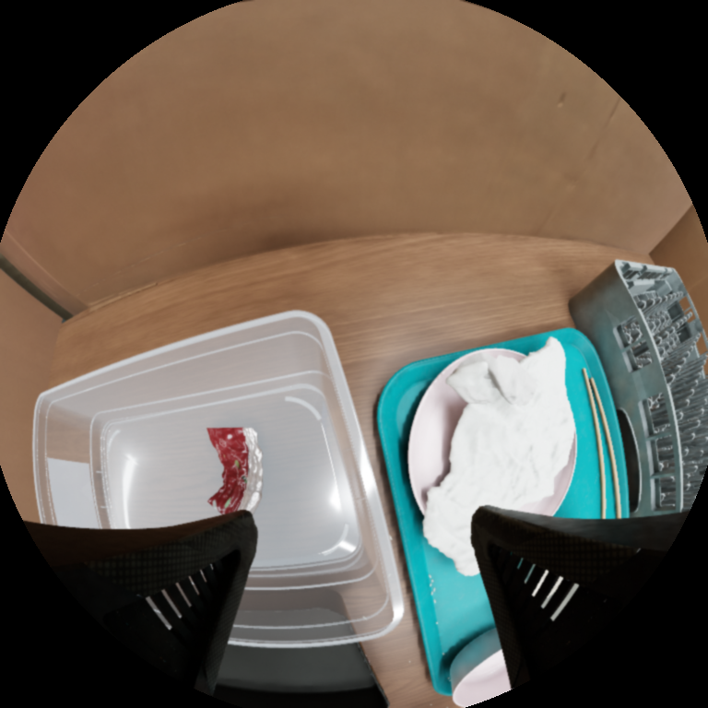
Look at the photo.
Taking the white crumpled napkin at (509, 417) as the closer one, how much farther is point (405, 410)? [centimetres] 5.2
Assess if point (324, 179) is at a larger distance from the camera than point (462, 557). yes
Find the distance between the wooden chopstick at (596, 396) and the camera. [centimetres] 21.4
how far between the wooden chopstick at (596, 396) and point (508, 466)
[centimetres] 18.6
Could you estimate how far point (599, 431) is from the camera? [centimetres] 19.6
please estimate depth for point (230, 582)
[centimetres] 4.4
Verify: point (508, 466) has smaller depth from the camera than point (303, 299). yes
